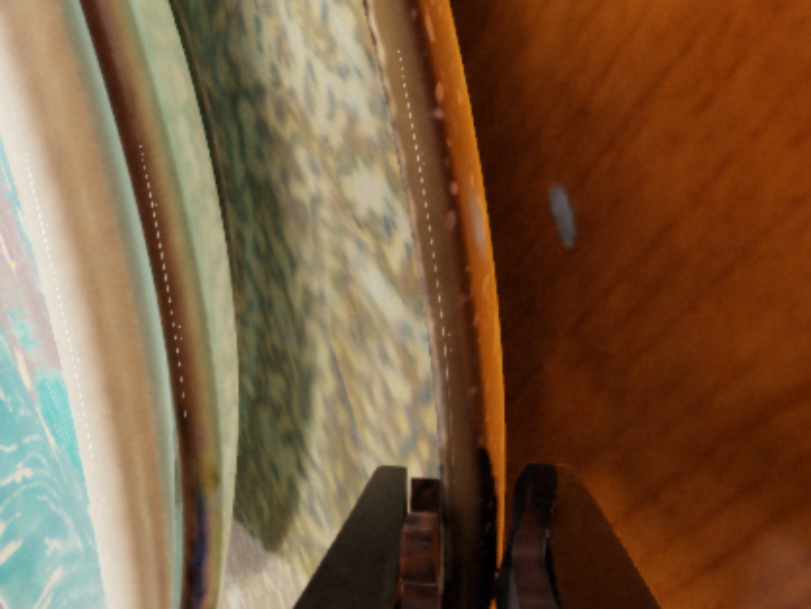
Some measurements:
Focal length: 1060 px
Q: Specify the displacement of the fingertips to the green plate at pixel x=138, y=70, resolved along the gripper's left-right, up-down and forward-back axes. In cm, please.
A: left 3.5 / up 3.2 / forward 3.2
